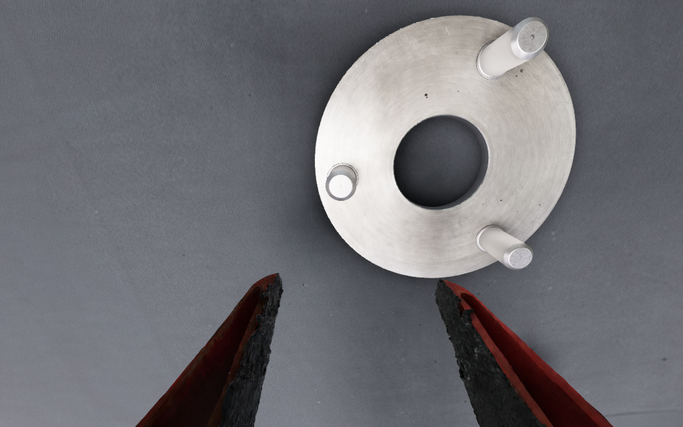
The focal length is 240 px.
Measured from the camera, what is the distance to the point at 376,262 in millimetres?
148

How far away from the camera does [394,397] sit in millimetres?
186

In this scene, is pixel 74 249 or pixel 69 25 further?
pixel 74 249

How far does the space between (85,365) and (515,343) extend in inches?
11.44

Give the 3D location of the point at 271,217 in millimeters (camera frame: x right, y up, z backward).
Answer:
(-44, -2, -151)

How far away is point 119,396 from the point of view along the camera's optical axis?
198 mm

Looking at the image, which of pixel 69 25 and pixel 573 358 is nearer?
pixel 69 25

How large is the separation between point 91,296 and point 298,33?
22.3 centimetres

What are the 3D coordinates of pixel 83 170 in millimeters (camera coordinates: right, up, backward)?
(-158, 26, -148)

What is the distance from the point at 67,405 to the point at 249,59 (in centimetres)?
31.1

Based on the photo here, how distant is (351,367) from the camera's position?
180 mm

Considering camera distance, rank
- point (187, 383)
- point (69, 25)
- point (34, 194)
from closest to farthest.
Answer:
point (187, 383) → point (69, 25) → point (34, 194)

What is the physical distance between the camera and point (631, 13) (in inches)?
4.59

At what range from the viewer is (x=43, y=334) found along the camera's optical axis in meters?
0.183

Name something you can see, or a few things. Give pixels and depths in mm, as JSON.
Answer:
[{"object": "silver carrier plate", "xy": [395, 82], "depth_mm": 121}]

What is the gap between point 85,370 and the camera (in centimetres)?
19.1

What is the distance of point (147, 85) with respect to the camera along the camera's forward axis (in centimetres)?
13.4

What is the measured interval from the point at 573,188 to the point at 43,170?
0.317 metres
